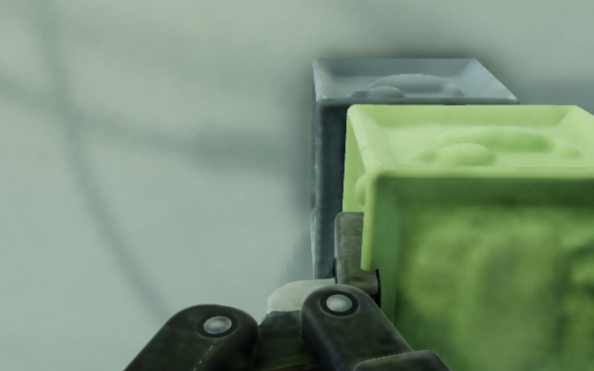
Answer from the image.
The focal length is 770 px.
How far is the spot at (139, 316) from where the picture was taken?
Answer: About 28.7 centimeters.
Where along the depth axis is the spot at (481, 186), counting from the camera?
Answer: About 13.0 centimeters.
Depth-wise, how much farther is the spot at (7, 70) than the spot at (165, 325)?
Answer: About 14.0 centimeters.
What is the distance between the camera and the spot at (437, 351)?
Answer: About 14.0 centimeters.
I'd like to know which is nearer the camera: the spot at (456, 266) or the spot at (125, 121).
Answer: The spot at (456, 266).
